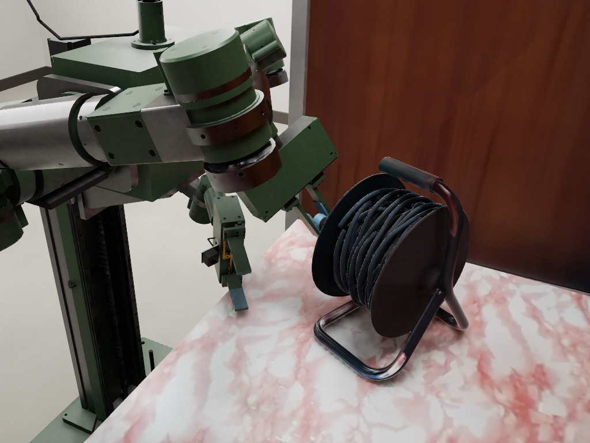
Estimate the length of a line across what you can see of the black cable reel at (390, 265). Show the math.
Physical span ~ 33.0 cm
Endpoints: (388, 378), (393, 158)
Span in the image = sqrt((393 - 388)**2 + (378 - 158)**2) = 220 px
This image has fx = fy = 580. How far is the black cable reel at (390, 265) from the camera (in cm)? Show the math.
Depth = focal length * physical span / span in the image = 580 * 33.0 / 220 = 87.0 cm
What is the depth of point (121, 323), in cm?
137.0
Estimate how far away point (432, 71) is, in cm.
112.6
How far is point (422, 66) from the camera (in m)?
1.130
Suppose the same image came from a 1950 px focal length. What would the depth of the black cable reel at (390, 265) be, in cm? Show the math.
Depth = focal length * physical span / span in the image = 1950 * 33.0 / 220 = 292.5 cm
